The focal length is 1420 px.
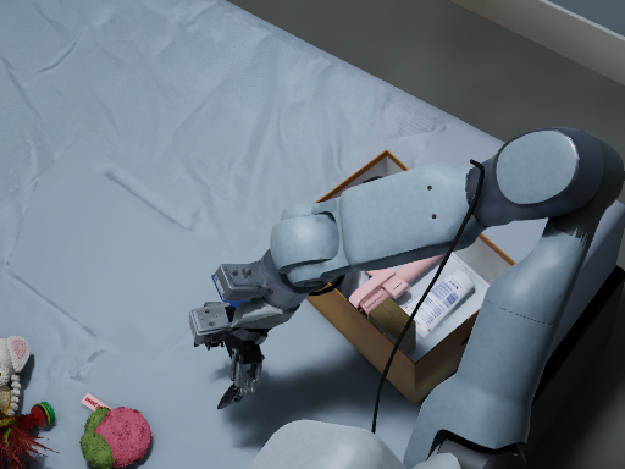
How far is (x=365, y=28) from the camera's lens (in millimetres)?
2961

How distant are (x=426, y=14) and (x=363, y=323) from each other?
119.0 cm

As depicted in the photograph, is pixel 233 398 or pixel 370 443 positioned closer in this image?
pixel 370 443

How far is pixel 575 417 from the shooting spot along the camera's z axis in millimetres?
2434

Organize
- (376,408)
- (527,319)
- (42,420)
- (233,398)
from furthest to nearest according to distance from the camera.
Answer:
(42,420)
(233,398)
(376,408)
(527,319)

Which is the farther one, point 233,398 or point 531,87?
point 531,87

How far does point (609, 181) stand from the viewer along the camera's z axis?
1.511m

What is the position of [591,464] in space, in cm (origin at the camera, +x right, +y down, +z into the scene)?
(46.8, 38.6, 238.3)

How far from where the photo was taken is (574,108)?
2814mm

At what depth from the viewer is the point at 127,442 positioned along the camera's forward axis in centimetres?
195.1

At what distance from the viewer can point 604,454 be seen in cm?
239.2

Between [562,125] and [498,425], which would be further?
[562,125]

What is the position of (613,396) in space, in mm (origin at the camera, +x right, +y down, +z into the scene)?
(519, 279, 2453)

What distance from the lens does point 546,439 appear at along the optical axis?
241.3 cm

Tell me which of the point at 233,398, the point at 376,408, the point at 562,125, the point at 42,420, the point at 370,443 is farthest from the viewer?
the point at 562,125

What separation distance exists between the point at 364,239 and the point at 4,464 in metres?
0.643

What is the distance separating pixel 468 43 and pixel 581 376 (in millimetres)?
814

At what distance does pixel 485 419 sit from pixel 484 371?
5.1cm

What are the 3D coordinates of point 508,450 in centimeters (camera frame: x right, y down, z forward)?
(21.2, 23.3, 153.9)

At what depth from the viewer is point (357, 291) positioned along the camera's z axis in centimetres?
204.5

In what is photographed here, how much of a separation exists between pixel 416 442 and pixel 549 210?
0.294 metres

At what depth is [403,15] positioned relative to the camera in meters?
2.977

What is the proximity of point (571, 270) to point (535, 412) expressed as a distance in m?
0.766
